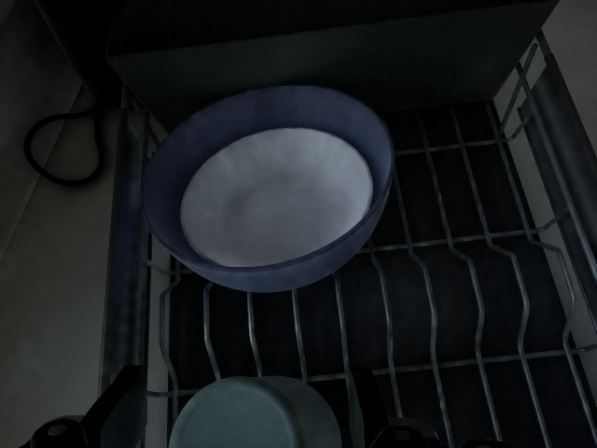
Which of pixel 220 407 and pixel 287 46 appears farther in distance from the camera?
pixel 287 46

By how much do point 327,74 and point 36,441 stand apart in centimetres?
30.7

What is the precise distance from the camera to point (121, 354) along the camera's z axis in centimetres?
29.6

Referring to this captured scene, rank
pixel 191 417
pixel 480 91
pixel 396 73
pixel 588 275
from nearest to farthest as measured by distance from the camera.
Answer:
pixel 191 417
pixel 588 275
pixel 396 73
pixel 480 91

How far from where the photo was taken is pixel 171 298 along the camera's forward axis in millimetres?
376

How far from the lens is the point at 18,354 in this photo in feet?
1.311

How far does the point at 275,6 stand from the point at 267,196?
0.149 metres

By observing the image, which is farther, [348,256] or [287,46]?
[287,46]

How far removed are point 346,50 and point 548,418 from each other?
0.298 m

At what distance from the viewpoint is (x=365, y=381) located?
0.145 m

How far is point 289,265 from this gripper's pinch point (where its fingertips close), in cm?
9.7

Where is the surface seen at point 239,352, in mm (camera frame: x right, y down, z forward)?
(-46, 100, 363)

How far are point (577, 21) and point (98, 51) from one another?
49.6cm

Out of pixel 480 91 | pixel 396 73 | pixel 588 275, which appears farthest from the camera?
pixel 480 91

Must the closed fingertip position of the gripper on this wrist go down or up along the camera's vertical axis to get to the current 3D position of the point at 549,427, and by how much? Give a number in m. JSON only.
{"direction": "down", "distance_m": 0.086}

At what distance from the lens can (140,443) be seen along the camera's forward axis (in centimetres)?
30.5

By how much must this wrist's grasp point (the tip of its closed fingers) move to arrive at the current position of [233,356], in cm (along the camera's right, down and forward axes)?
(-3.4, 4.6, 19.7)

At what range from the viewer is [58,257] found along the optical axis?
435 mm

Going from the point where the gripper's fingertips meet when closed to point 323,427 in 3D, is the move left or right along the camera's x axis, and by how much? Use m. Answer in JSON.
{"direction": "right", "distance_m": 0.030}

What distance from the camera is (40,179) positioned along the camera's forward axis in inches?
18.61

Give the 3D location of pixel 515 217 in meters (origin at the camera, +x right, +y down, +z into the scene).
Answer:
(0.180, -0.005, 0.387)

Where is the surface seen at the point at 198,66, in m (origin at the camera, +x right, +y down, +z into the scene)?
(-0.072, -0.113, 0.335)

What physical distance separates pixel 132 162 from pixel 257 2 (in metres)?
0.157

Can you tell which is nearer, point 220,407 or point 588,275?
point 220,407

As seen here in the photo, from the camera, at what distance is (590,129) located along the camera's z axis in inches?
17.59

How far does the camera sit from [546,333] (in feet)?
1.147

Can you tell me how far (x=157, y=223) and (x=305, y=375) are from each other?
14.5 centimetres
